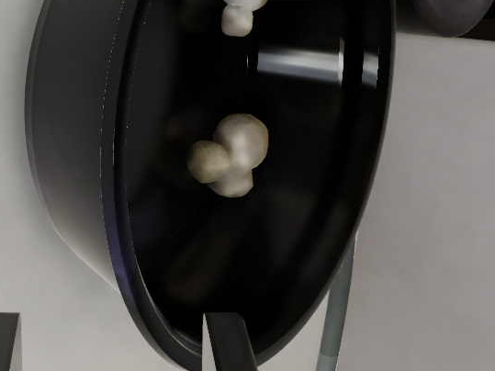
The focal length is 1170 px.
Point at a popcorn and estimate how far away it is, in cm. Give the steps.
Pixel: (245, 144)
Opposite edges: (208, 186), (254, 116)
Span in the image = √((254 − 208)² + (186 − 116)²) = 84 px
True span ≈ 3.1 cm
Distance from the camera = focal length × true span / span in the image = 1170 × 3.1 / 84 = 43.2 cm
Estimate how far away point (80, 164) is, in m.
0.337
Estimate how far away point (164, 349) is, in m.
0.350
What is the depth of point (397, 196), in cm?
118.3
